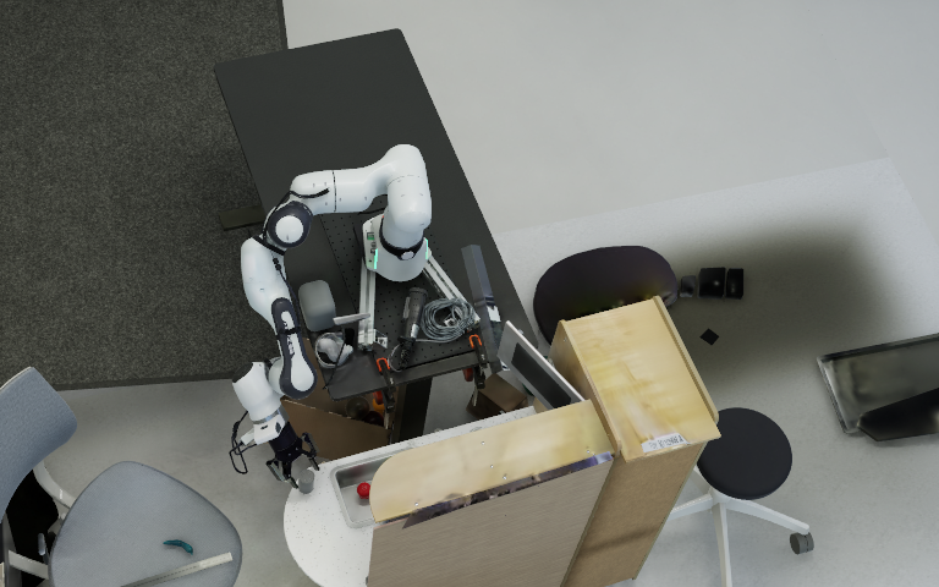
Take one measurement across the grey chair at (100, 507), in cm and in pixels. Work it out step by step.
True span: about 39.3 cm
Edges: (46, 579), (135, 462)
Apparent span = sqrt((135 - 46)^2 + (579 - 462)^2) = 147 px
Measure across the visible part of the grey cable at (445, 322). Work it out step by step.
True span: about 12.3 cm
Edges: (445, 298), (445, 342)
Apparent span = 342 - 298 = 44 px
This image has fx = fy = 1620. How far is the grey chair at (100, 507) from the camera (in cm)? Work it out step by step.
Distance from the camera = focal length * true span / apparent span = 1620 * 39.3 / 147 = 433.1 cm
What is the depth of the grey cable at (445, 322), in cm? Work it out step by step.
Distance from the camera = focal length * true span / apparent span = 1620 * 12.3 / 44 = 452.9 cm
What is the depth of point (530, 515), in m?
4.117
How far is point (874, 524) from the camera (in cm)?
510.6
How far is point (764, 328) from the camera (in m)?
5.460
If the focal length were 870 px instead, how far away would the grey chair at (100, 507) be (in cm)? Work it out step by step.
Distance from the camera = focal length * true span / apparent span = 870 * 39.3 / 147 = 232.6 cm
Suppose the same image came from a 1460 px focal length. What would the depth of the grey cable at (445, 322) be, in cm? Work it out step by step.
Distance from the camera = focal length * true span / apparent span = 1460 * 12.3 / 44 = 408.1 cm
